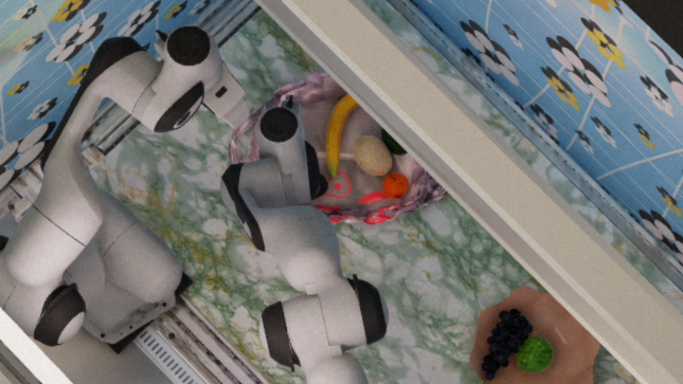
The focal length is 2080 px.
> How much distance separates the camera from the yellow banana at (x=338, y=114)?
[A] 1.90 metres [B] 4.10 metres
[B]
> Depth of the point at (x=173, y=229) from the viewer?
[A] 28.20 metres [B] 4.09 metres [C] 14.82 metres [D] 7.79 metres
[B]
> What's the z-distance of the point at (x=158, y=370) from the camera?
[A] 7.12 metres [B] 22.15 metres [C] 4.04 metres [D] 12.56 metres
[C]
> How far off is the dark grapes at (x=518, y=324) from whoever took this picture?
[A] 3.97 metres [B] 12.48 metres [C] 7.03 metres [D] 2.24 metres
[A]
